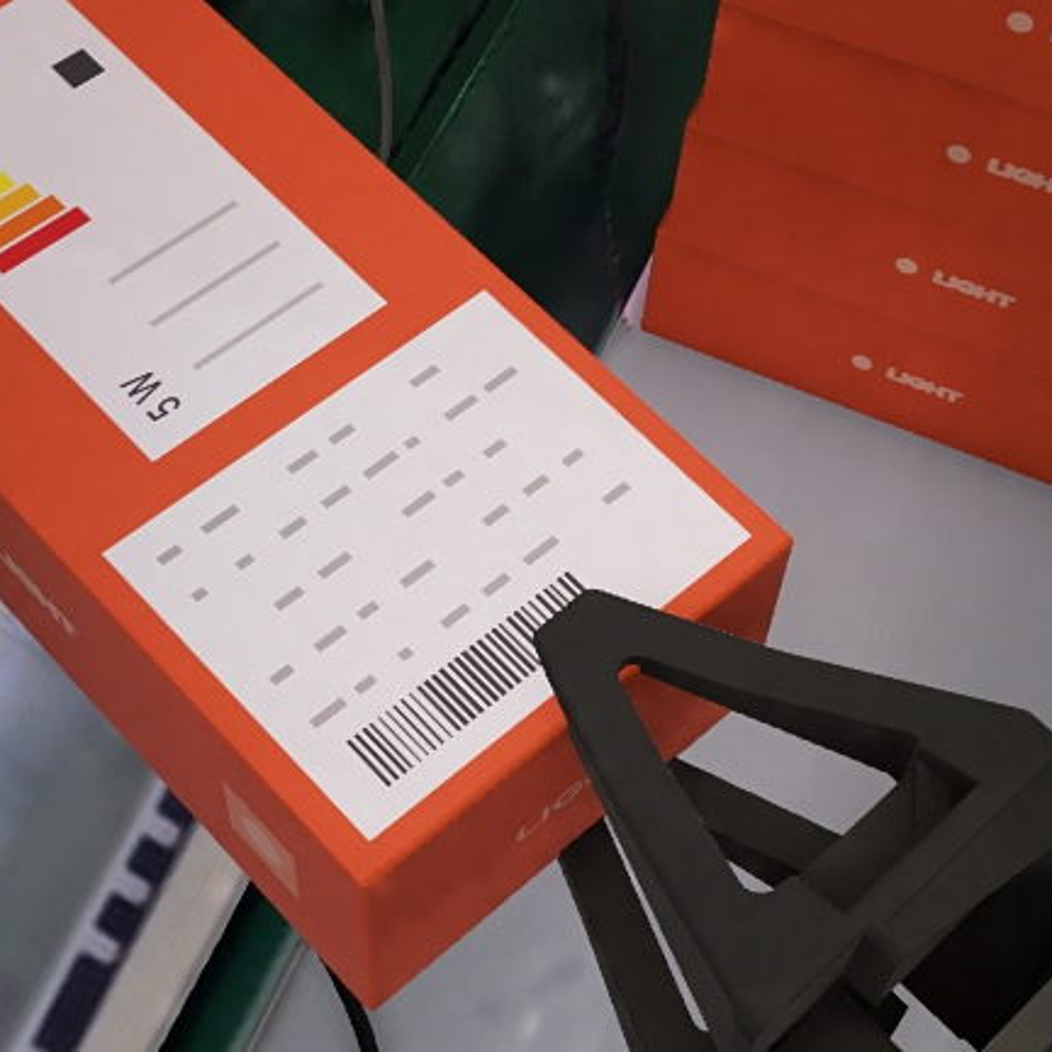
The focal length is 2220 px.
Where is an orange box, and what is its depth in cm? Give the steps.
Pixel: (210, 293)
Endpoints: (7, 608), (443, 217)
Span in pixels = √((443 - 7)² + (608 - 217)²) = 586 px
True span ≈ 10.5 cm
Distance = focal length × true span / span in pixels = 2220 × 10.5 / 586 = 39.8 cm
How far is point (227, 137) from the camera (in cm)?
40.2
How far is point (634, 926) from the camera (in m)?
0.387
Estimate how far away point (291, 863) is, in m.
0.356
